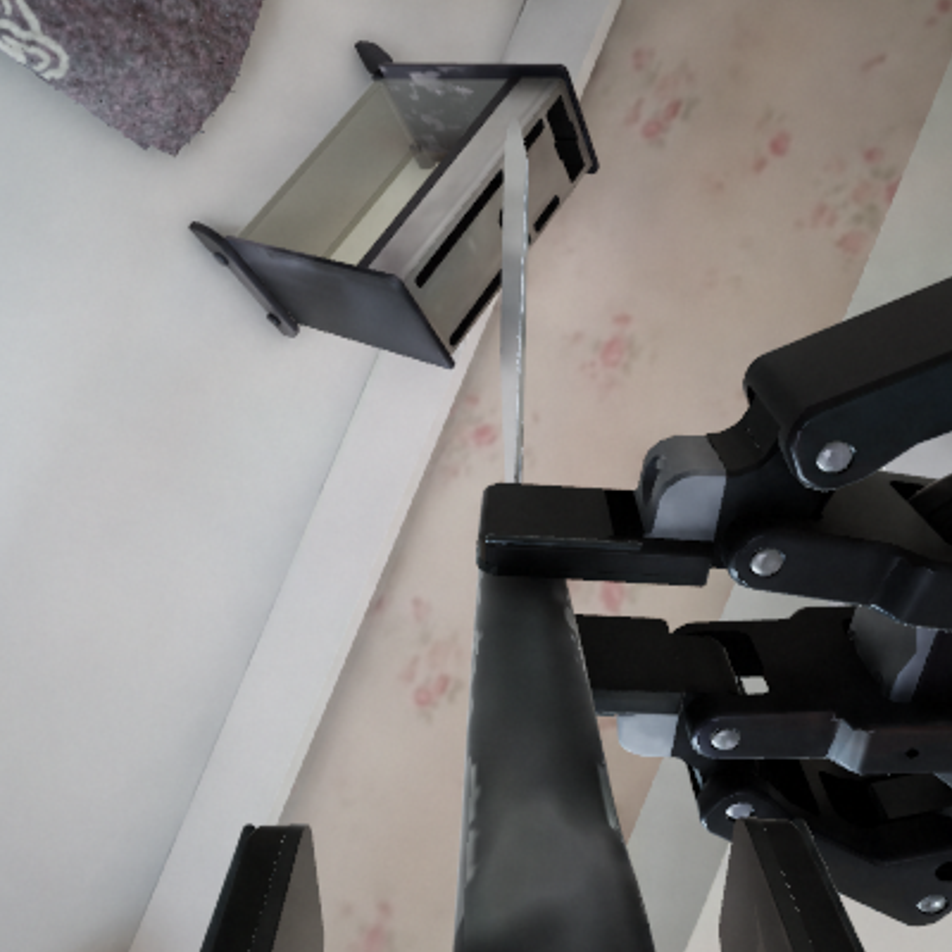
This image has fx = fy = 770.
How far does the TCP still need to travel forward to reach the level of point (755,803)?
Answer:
4 cm
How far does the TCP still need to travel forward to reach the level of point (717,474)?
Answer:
4 cm
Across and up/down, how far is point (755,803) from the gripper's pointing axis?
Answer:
right by 5 cm, then down by 3 cm
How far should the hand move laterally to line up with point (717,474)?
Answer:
right by 3 cm
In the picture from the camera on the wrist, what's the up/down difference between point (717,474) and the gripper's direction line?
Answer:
up by 3 cm
